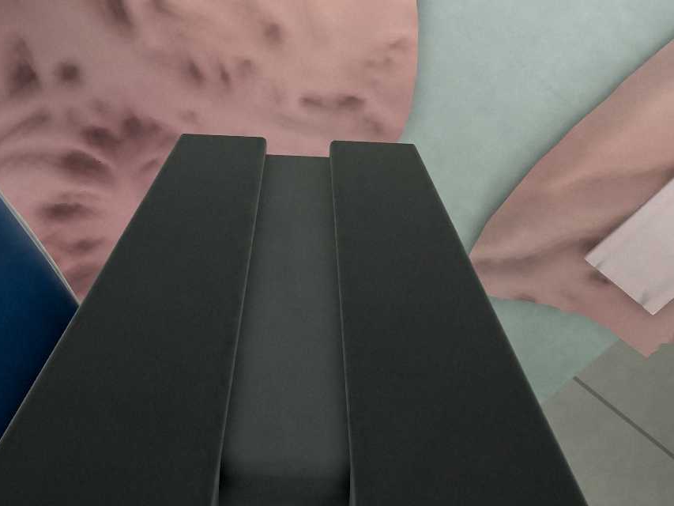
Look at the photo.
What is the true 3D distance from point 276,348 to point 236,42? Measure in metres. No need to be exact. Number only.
0.25
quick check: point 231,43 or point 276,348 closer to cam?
point 276,348
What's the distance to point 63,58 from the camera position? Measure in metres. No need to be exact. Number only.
0.27
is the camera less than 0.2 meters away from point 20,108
Nope.
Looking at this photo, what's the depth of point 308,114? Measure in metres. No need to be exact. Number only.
0.29
